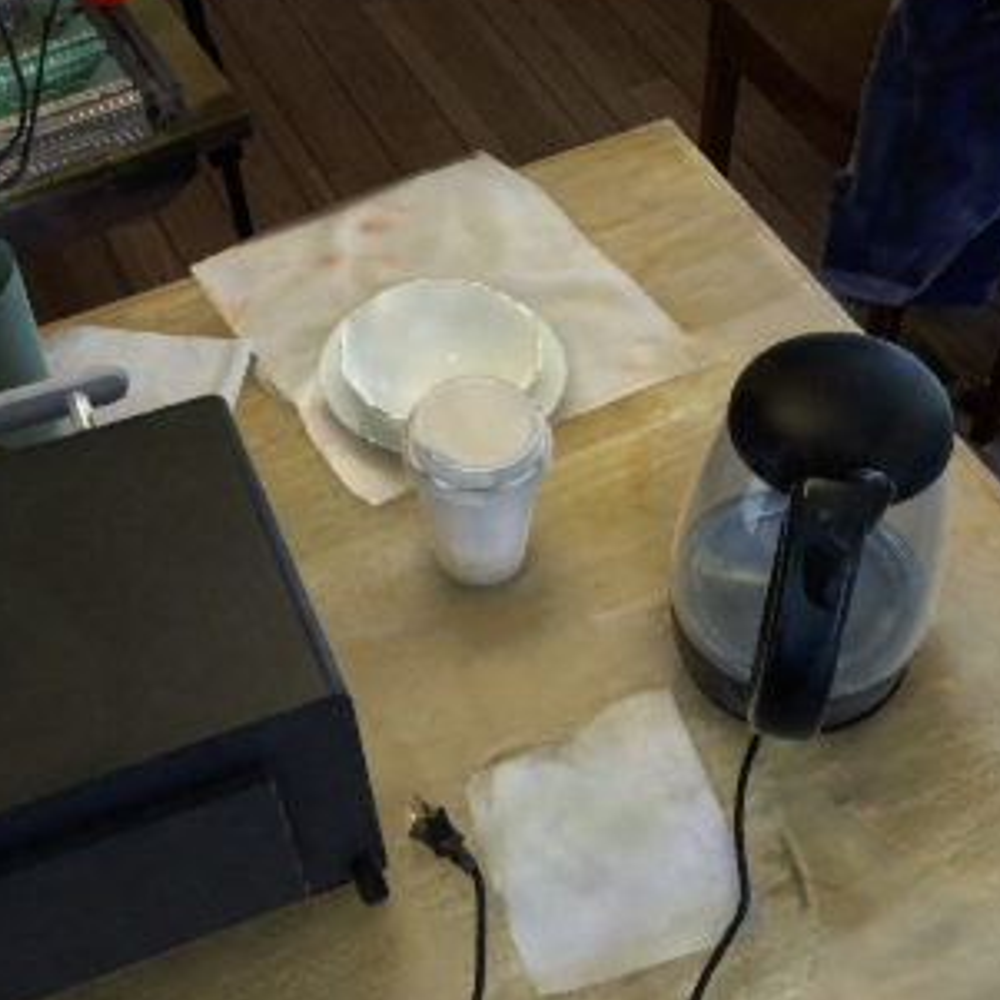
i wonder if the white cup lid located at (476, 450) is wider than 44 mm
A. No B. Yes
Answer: B
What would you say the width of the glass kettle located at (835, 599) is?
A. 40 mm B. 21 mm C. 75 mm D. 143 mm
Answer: D
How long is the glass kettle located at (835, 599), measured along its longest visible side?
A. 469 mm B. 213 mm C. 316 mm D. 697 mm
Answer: B
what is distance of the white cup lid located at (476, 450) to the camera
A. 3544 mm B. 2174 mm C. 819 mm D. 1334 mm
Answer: C
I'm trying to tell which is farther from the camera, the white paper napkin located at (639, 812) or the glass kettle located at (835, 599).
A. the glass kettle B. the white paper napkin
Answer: B
